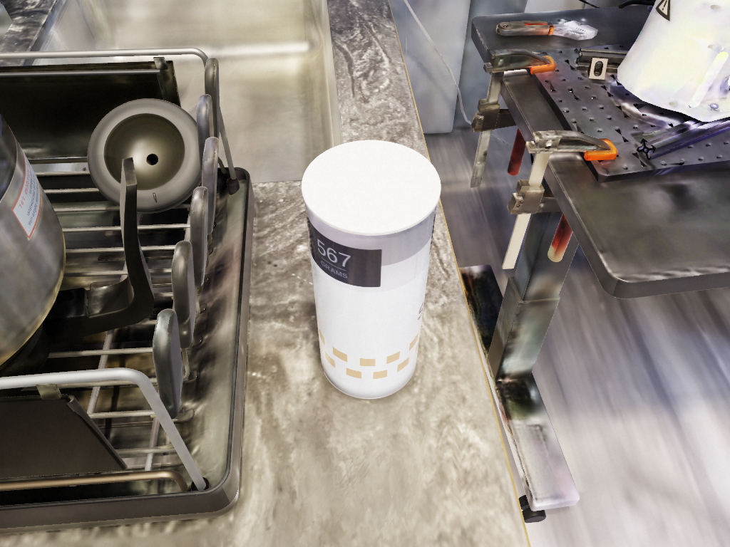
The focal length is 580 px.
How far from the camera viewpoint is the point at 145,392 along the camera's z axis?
0.856ft

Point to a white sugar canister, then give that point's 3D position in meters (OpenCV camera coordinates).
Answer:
[357,286], at (-0.004, 0.007, 0.328)

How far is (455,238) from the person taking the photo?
1705mm

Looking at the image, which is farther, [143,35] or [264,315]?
[143,35]

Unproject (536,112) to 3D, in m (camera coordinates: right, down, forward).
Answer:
(0.240, -0.225, 0.814)

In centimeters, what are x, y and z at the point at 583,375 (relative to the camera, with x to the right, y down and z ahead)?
(53.1, 24.8, 141.2)

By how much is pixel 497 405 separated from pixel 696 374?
53.5 centimetres

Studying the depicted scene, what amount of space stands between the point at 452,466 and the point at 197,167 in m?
0.284

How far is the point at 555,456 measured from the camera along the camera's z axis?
1.175 metres

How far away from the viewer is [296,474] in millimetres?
392

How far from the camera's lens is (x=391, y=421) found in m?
0.418

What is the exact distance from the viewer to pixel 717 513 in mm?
1205

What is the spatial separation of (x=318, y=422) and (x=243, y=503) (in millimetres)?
74

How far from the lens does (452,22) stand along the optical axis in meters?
1.688

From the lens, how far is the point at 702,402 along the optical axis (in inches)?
53.86

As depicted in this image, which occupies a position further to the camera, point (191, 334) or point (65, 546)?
point (65, 546)

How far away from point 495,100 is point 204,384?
26.59 inches

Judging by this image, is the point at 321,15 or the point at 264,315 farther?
the point at 321,15
